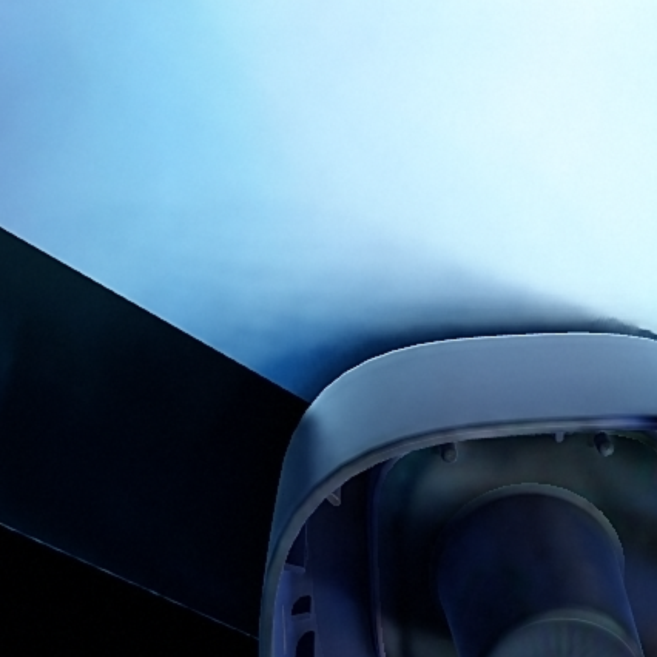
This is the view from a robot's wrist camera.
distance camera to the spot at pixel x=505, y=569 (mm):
193
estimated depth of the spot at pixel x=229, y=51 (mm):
198
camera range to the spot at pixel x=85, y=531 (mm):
222
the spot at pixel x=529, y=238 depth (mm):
207
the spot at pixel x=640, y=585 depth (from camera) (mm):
216
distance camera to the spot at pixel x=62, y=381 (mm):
215
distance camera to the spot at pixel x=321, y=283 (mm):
209
